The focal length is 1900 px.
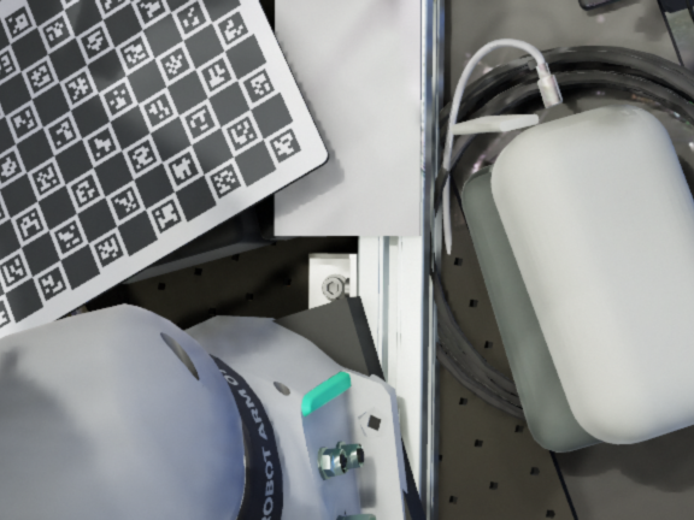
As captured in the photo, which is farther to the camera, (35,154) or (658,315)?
(35,154)

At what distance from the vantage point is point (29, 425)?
681mm

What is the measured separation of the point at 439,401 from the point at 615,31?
0.232m

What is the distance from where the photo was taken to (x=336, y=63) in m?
1.066

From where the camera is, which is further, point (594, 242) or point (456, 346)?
point (456, 346)

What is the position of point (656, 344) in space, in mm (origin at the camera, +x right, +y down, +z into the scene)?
(157, 43, 963)

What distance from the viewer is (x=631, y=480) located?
1.069 m

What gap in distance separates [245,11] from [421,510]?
0.297 metres

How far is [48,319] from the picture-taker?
108.3 cm

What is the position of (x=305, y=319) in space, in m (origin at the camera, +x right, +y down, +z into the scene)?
(-0.023, 0.033, 1.048)

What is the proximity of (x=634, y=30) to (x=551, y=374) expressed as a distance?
203 millimetres

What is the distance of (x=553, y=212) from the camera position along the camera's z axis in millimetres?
970

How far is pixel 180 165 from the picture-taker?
107.0cm

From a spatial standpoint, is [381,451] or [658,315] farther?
[381,451]

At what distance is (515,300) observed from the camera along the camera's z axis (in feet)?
3.378

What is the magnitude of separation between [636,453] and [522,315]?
0.364 feet

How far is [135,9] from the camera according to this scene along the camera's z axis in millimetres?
1103

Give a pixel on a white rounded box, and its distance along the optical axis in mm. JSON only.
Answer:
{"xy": [599, 342], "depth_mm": 964}
